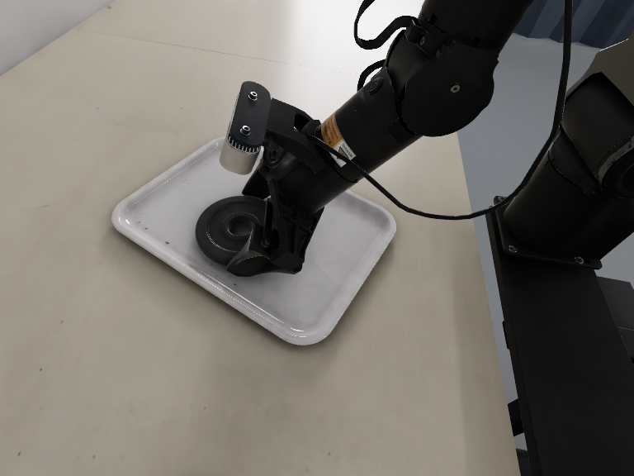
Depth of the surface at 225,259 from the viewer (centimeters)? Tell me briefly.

Somewhere near 34.8 cm.

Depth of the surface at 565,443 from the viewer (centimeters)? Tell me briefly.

Somewhere near 25.9 cm.

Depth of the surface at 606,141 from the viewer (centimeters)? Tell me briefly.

Somewhere near 26.2 cm.

